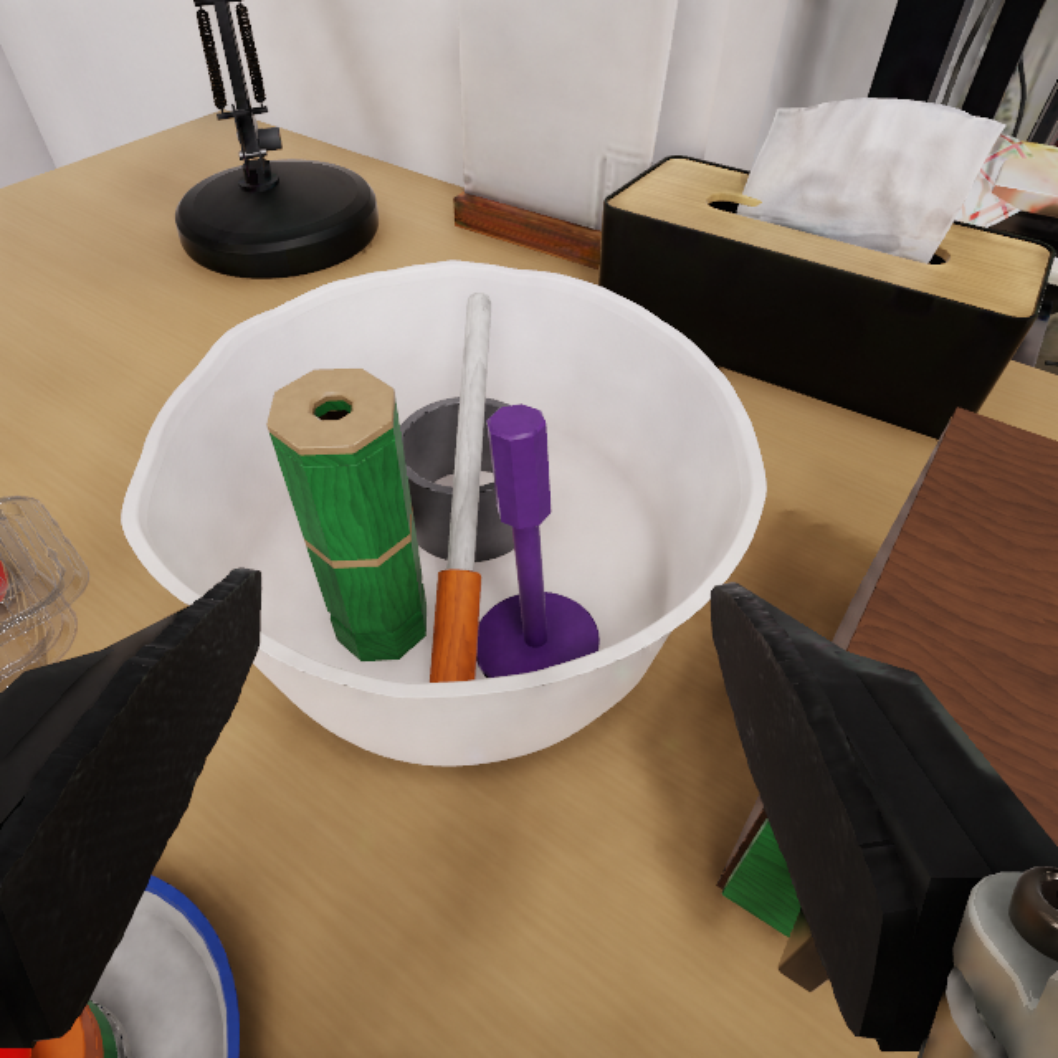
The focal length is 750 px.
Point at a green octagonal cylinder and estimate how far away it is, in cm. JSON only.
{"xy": [346, 424], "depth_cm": 23.0}
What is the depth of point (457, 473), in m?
0.310
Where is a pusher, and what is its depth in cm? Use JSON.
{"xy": [529, 619], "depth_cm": 29.9}
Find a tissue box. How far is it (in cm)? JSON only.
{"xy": [772, 326], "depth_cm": 42.7}
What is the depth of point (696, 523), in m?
0.303
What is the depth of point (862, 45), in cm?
70.7
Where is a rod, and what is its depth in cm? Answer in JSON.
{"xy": [460, 592], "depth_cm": 29.2}
